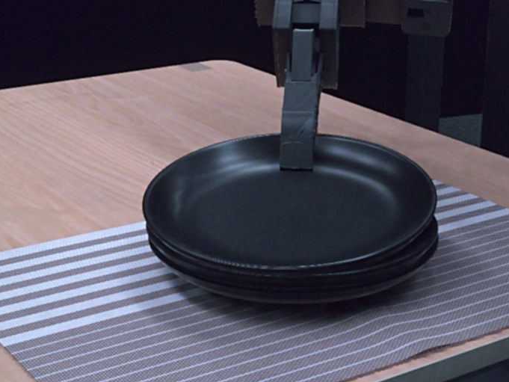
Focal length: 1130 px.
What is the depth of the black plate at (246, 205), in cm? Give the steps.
Physical span ≈ 20.9 cm
Edges: (142, 203), (437, 203)
Apparent span = 437 − 142 = 295 px
Depth = focal length × physical span ÷ apparent span = 1130 × 20.9 ÷ 295 = 80.1 cm
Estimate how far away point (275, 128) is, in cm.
119.0
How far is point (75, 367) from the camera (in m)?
0.688
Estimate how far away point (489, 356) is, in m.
0.731
